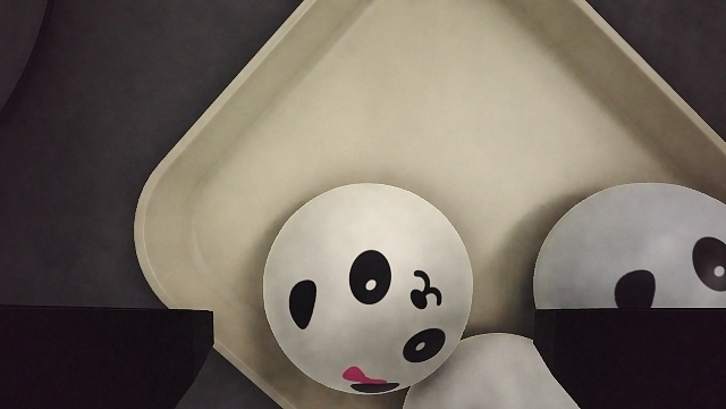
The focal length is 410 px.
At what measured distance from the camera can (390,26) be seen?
148 mm

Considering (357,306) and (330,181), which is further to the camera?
(330,181)

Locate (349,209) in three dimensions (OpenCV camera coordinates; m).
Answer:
(-0.004, 0.001, 0.120)

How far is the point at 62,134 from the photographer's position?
0.504 ft

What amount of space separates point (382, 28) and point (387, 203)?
68 millimetres

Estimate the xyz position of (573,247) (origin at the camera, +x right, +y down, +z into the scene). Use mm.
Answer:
(65, 13, 127)

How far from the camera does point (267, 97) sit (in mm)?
145

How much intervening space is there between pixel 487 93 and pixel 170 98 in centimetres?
11.6

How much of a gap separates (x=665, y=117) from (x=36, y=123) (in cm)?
22.5

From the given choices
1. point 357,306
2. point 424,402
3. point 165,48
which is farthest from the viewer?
point 165,48

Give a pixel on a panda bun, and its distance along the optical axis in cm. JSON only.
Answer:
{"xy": [397, 318], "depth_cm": 11.0}

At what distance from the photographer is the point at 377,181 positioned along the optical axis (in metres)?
0.152

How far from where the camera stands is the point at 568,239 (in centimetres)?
12.9

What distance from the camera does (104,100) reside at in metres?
0.153

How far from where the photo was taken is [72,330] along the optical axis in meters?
0.061

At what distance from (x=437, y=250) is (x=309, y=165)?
0.060 m

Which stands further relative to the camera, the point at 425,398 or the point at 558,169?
the point at 558,169

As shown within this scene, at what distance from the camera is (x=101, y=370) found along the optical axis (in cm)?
6.6
